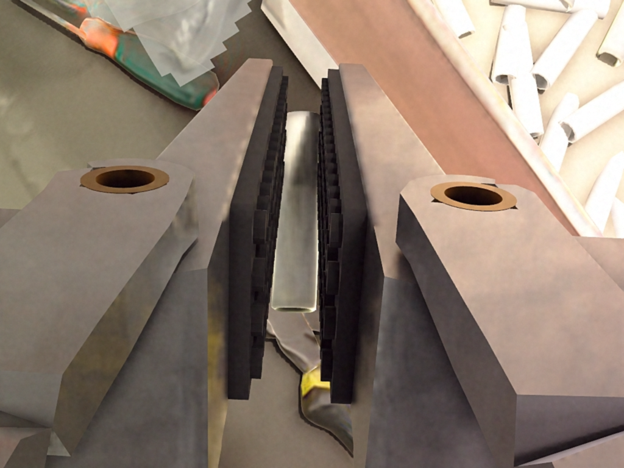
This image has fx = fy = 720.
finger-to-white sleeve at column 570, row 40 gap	10 centimetres
